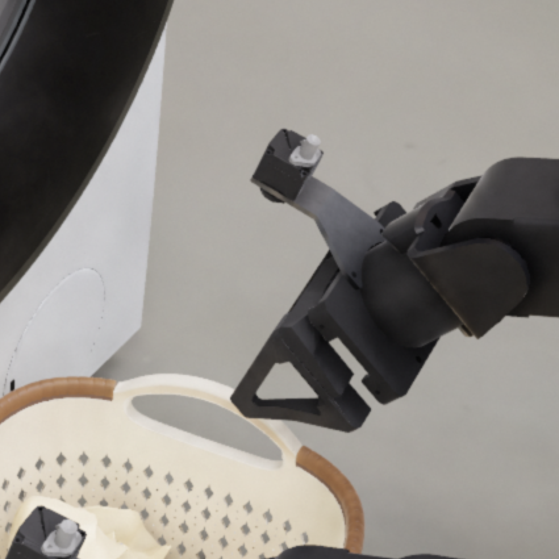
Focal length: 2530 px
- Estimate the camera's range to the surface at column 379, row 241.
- 4.3 feet
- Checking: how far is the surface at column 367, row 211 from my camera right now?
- 6.0 feet
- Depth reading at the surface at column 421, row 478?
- 5.3 feet
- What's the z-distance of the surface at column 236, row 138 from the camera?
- 6.2 feet
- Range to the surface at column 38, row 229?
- 4.4 feet
